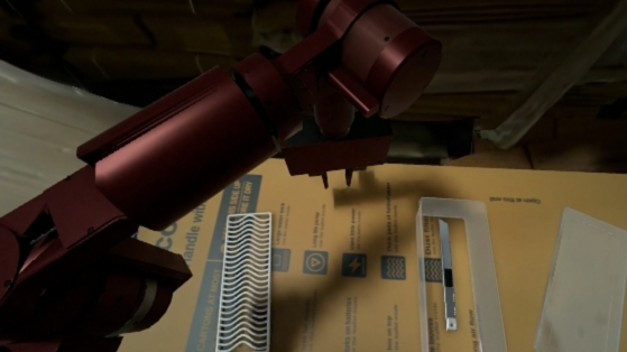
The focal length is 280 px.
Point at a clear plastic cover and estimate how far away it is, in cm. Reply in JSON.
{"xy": [597, 309], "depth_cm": 48.1}
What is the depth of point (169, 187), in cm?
15.8
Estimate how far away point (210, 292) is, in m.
0.500
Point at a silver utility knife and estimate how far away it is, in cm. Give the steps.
Position in the image: (445, 252)
Edge pixels: (442, 221), (451, 330)
Span in pixels = √((451 - 442)² + (330 - 221)²) = 109 px
Real span ≈ 19.4 cm
Distance = focal length × real span / span in pixels = 280 × 19.4 / 109 = 49.8 cm
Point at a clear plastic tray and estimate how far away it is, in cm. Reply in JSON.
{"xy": [487, 286], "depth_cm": 46.0}
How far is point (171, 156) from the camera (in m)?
0.153
